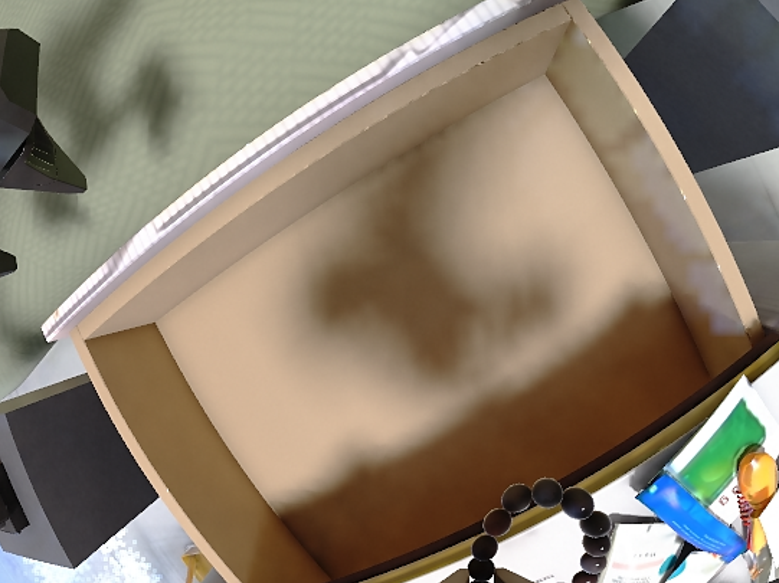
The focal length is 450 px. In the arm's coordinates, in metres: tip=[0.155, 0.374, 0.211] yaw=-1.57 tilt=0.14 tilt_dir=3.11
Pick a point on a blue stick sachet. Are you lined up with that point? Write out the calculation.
Blue stick sachet: pixel (684, 521)
Where the gripper would land: (471, 412)
Error right in the image ≈ 0.107 m
Error up in the image ≈ -0.012 m
Image right, in the arm's axes = (cos(yaw), sin(yaw)) = (cos(-1.57), sin(-1.57)) = (0.001, -1.000)
Image up, in the arm's axes = (-sin(yaw), cos(yaw)) = (1.000, 0.001)
Move = error right × image right + error up × image up = 0.107 × (0.001, -1.000) + (-0.012) × (1.000, 0.001) = (-0.012, -0.107) m
Goal = tip + move = (0.155, 0.374) + (-0.012, -0.107) = (0.143, 0.267) m
Length of the move = √((-0.012)² + (-0.107)²) = 0.108 m
Lined up (within 0.02 m)? 0.108 ≥ 0.02, so no
